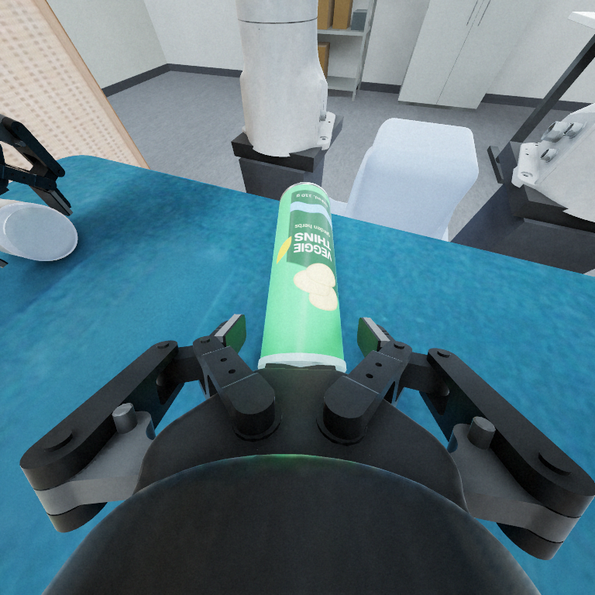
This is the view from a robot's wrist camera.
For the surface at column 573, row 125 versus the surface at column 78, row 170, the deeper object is the surface at column 78, row 170.
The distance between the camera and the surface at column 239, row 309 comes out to 21.5 cm.
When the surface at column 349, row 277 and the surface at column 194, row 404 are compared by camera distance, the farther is the surface at column 349, row 277.
